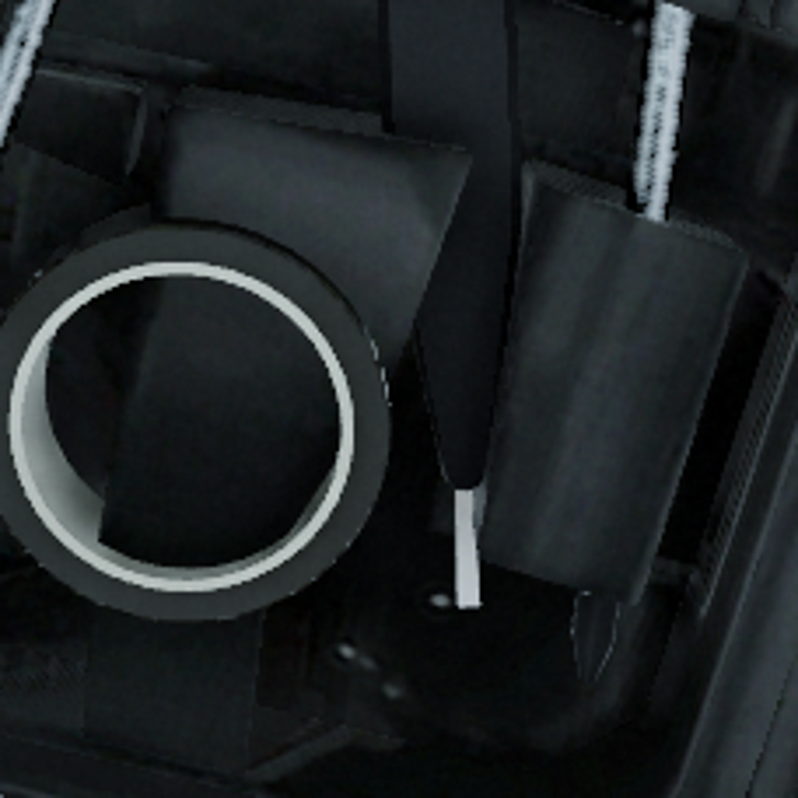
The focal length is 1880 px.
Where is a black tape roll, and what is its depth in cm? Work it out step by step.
Pixel: (26, 470)
Edges: (93, 601), (272, 242)
Size in pixels = sqrt((272 - 93)^2 + (601 - 242)^2) = 401 px
Real size ≈ 5.1 cm
Distance from the camera = focal length * real size / size in pixels = 1880 * 5.1 / 401 = 23.9 cm
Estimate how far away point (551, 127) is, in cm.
23.1
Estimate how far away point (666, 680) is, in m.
0.263
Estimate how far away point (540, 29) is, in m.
0.228
